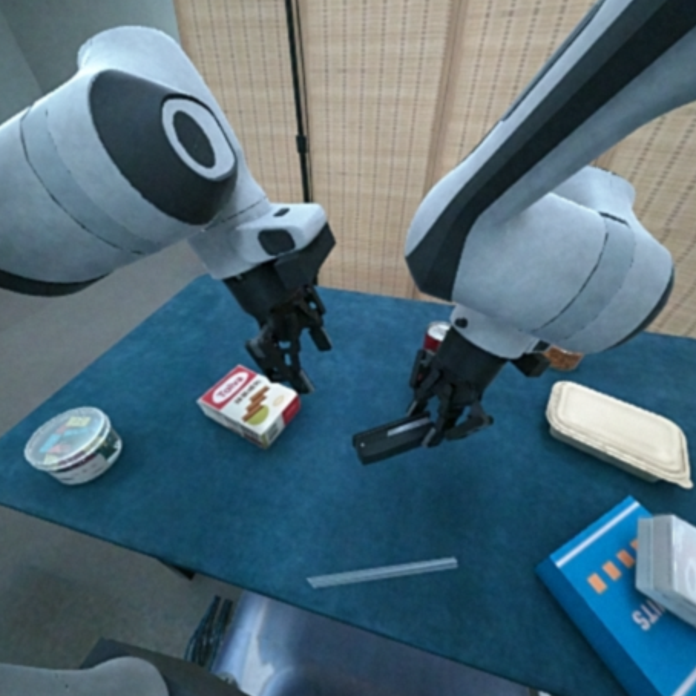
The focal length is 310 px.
Between the black stapler @ (391, 442) and the spot at pixel (356, 284), the one more in the foreground is the black stapler @ (391, 442).
Between the straw @ (420, 566) and the spot at pixel (261, 492), the one more in the foreground is the straw @ (420, 566).
Between the blue snack box @ (630, 632) and the spot at pixel (203, 31), the one more in the foreground is the blue snack box @ (630, 632).
Between the spot at pixel (517, 105) and the spot at pixel (382, 276), the one more in the foreground is the spot at pixel (517, 105).
Between the spot at pixel (16, 641) and the spot at pixel (319, 612), the one more in the foreground is the spot at pixel (319, 612).
